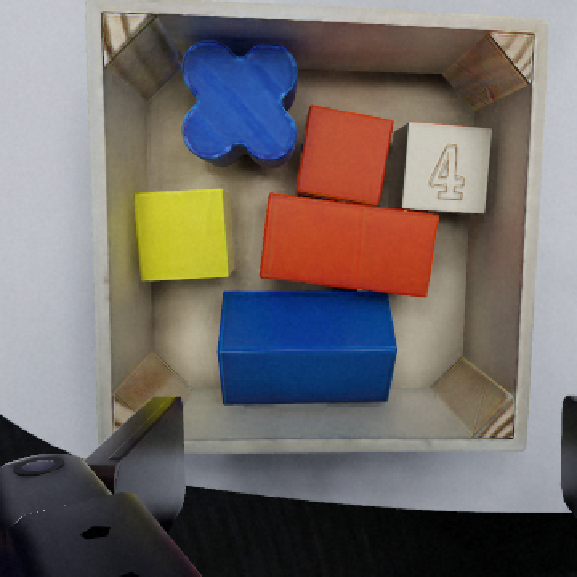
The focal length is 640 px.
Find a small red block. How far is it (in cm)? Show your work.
Pixel: (334, 169)
Edge pixels: (301, 148), (386, 163)
Size in the image = √((386 − 301)² + (163 − 148)²) = 86 px
Physical size ≈ 2.9 cm
Depth = focal length × physical size / size in the image = 640 × 2.9 / 86 = 21.6 cm
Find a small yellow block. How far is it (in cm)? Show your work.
Pixel: (165, 252)
Edge pixels: (137, 237), (232, 231)
Size in the image = √((232 − 137)² + (237 − 231)²) = 95 px
Physical size ≈ 3.2 cm
Depth = focal length × physical size / size in the image = 640 × 3.2 / 95 = 21.6 cm
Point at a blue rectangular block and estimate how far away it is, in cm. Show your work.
Pixel: (260, 351)
Edge pixels: (218, 348), (397, 344)
Size in the image = √((397 − 218)² + (348 − 344)²) = 179 px
Physical size ≈ 5.9 cm
Depth = focal length × physical size / size in the image = 640 × 5.9 / 179 = 21.1 cm
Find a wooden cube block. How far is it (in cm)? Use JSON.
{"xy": [454, 178], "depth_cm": 21.5}
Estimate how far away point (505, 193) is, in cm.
20.8
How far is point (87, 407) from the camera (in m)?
0.248
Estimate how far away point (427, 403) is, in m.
0.235
